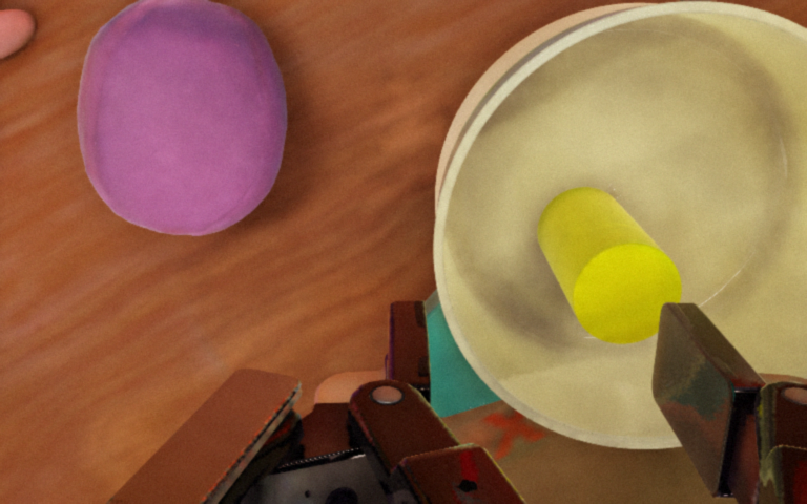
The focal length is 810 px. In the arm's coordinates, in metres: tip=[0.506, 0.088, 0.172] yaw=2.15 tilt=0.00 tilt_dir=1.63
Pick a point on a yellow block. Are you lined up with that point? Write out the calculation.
Yellow block: pixel (628, 295)
Spot straight below the gripper: (486, 201)
Error right in the picture ~ 0.033 m
Error up in the picture ~ -0.010 m
Picture right, in the arm's axes = (cos(yaw), sin(yaw)) = (cos(2.15), sin(2.15)) = (-0.547, 0.837)
Picture up, in the arm's axes = (-sin(yaw), cos(yaw)) = (-0.837, -0.547)
Move = error right * picture right + error up * picture up = 0.033 * (-0.547, 0.837) + (-0.010) * (-0.837, -0.547) = (-0.010, 0.033) m
New position = tip + move = (0.506, 0.088) + (-0.010, 0.033) = (0.496, 0.121) m
Length of the move = sqrt((-0.010)**2 + 0.033**2) = 0.034 m
Lined up (within 0.02 m)? 0.034 >= 0.02, so no
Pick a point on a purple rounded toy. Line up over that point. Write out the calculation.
Purple rounded toy: pixel (147, 88)
Spot straight below the gripper: (486, 201)
Error right in the picture ~ -0.092 m
Error up in the picture ~ 0.044 m
Picture right, in the arm's axes = (cos(yaw), sin(yaw)) = (cos(2.15), sin(2.15)) = (-0.547, 0.837)
Picture up, in the arm's axes = (-sin(yaw), cos(yaw)) = (-0.837, -0.547)
Move = error right * picture right + error up * picture up = -0.092 * (-0.547, 0.837) + 0.044 * (-0.837, -0.547) = (0.013, -0.101) m
New position = tip + move = (0.506, 0.088) + (0.013, -0.101) = (0.519, -0.013) m
Length of the move = sqrt(0.013**2 + (-0.101)**2) = 0.102 m
Lined up already (within 0.02 m)? 0.102 >= 0.02, so no
